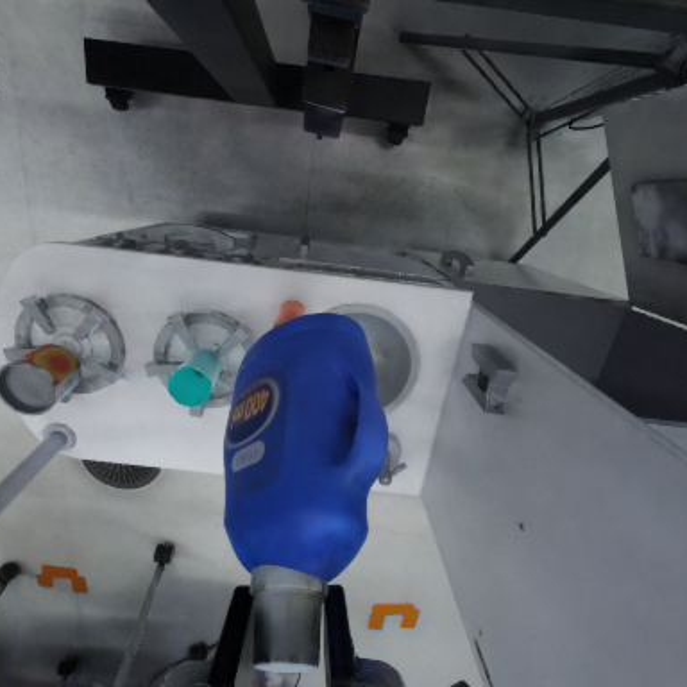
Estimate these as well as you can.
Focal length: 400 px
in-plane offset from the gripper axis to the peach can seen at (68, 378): 271 millimeters to the left, 20 millimeters up
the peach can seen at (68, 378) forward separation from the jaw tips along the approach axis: 333 millimeters
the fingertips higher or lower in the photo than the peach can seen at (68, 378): lower
